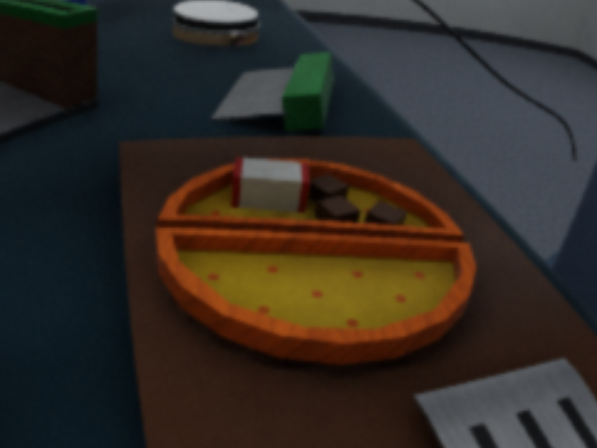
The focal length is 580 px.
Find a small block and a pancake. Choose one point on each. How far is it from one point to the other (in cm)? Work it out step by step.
Small block: at (291, 194), depth ≈ 21.1 cm
Pancake: at (412, 285), depth ≈ 19.2 cm
Difference across the image ≈ 5.4 cm
Depth difference = 21.1 - 19.2 = 1.9 cm
Total distance = √(difference across the image² + depth difference²) = √(5.4² + 1.9²) = 5.7 cm
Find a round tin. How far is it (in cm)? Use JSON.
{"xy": [209, 30], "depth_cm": 43.7}
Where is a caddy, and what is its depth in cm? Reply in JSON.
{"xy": [35, 63], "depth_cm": 29.3}
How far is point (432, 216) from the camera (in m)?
0.220
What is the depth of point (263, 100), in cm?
33.7
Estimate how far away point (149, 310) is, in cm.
17.1
